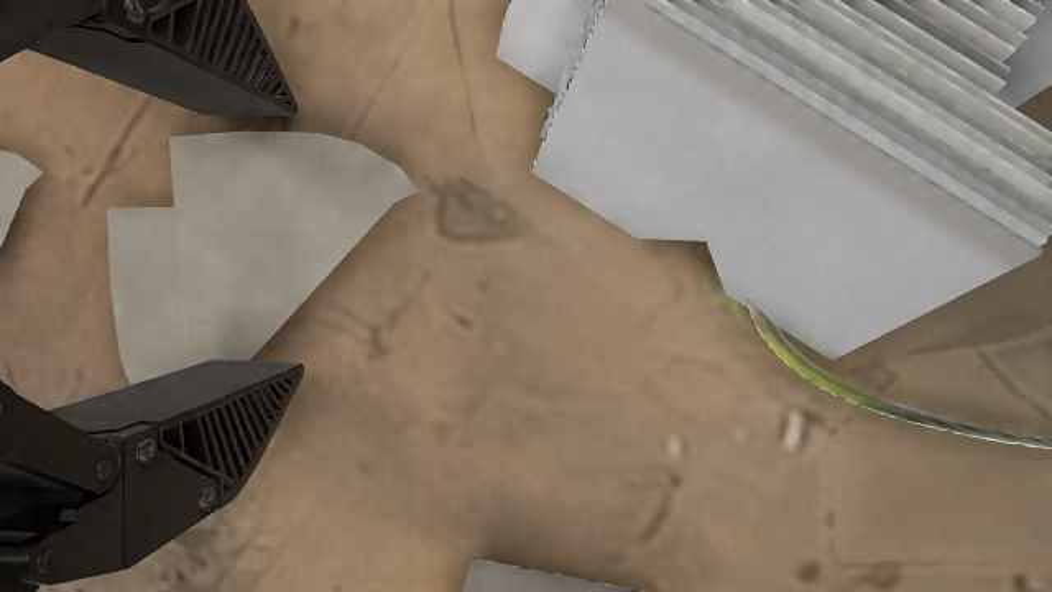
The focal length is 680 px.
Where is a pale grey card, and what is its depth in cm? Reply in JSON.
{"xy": [235, 263], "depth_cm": 18.9}
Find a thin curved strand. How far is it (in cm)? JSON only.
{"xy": [809, 367], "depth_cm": 17.8}
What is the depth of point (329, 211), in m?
0.185
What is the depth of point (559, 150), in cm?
16.9
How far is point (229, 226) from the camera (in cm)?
18.8
